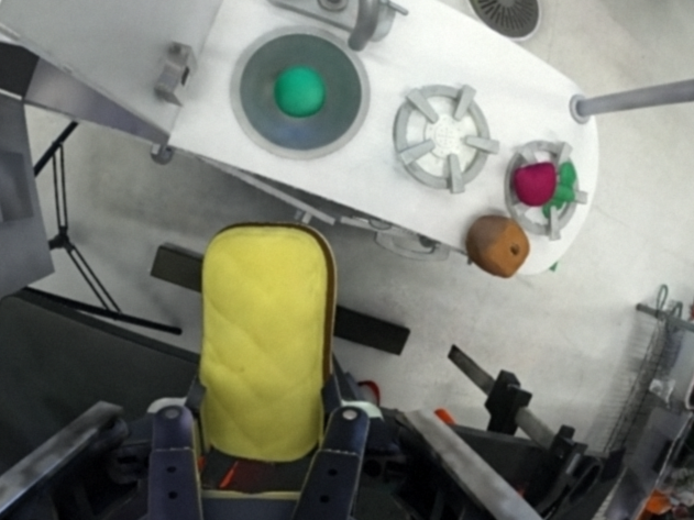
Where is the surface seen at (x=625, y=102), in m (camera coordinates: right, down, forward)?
(0.365, -0.200, 0.471)

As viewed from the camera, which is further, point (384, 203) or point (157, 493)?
point (384, 203)

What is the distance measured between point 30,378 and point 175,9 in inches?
11.89

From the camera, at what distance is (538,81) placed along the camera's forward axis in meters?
0.555

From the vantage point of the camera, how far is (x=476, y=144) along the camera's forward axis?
0.521 meters

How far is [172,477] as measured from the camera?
8.9cm

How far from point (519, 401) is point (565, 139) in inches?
15.63

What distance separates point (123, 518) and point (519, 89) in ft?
2.167

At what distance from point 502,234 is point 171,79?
1.305 ft

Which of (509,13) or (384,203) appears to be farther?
(509,13)

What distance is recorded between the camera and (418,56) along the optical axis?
1.681 ft

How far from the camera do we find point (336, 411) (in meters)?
0.128

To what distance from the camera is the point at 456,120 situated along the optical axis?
1.692 ft

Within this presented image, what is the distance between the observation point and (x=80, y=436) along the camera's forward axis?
0.099 m

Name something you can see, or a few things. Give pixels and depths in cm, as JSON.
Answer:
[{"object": "pink plush beet", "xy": [537, 194], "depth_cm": 52.1}, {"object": "grey tap spout", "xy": [367, 28], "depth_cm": 35.9}, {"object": "grey panel", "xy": [155, 148], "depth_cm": 57.1}]

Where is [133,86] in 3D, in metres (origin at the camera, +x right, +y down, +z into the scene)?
(-0.151, -0.128, 0.276)

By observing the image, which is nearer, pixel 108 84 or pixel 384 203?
pixel 108 84

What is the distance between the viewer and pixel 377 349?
1.016 m
